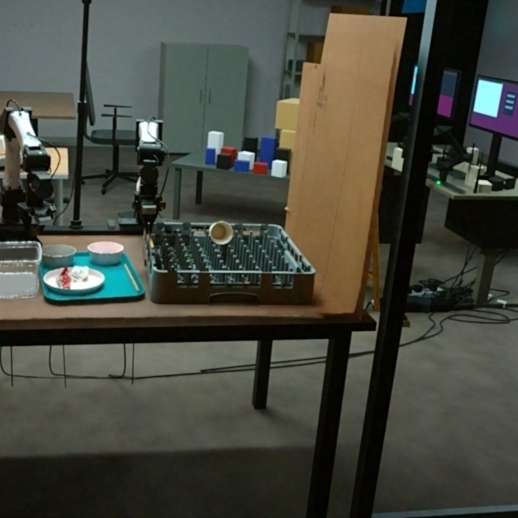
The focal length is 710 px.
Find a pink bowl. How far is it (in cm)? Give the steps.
Pixel: (113, 256)
Endpoints: (89, 253), (121, 253)
Size in the image = 121 - 89 = 32 px
Real size ≈ 10.9 cm
Depth = focal length * real size / size in the image = 710 * 10.9 / 32 = 241.8 cm
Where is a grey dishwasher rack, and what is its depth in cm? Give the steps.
Pixel: (277, 279)
Endpoints: (144, 263), (310, 264)
Size in the image = sqrt((310 - 144)^2 + (264 - 263)^2) = 166 px
Real size ≈ 51.8 cm
Depth = focal length * real size / size in the image = 710 * 51.8 / 166 = 221.6 cm
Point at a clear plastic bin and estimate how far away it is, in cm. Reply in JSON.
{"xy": [4, 270], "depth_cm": 209.0}
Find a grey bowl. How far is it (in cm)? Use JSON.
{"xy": [48, 261], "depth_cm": 232.0}
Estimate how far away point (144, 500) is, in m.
2.41
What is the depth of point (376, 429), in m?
2.17
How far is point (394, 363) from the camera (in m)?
2.10
